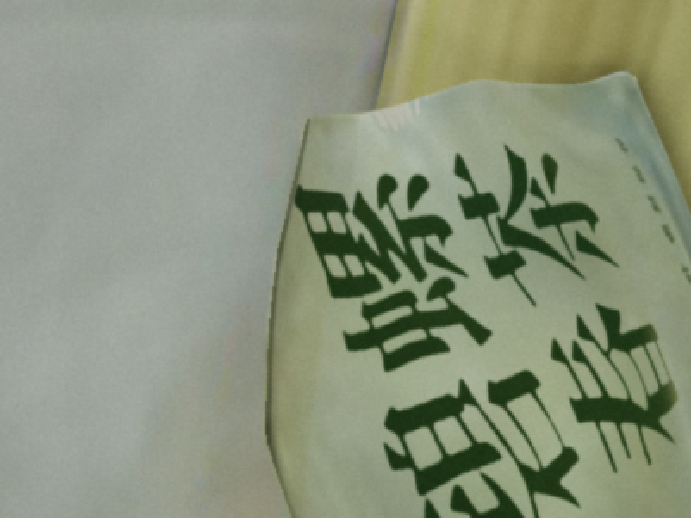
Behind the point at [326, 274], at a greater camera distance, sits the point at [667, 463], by 0.042m.
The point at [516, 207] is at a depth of 0.259m.
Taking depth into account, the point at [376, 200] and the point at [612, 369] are 0.075m apart.
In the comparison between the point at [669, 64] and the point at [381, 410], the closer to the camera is the point at [381, 410].
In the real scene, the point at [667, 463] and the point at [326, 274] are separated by 0.104m, point to point.
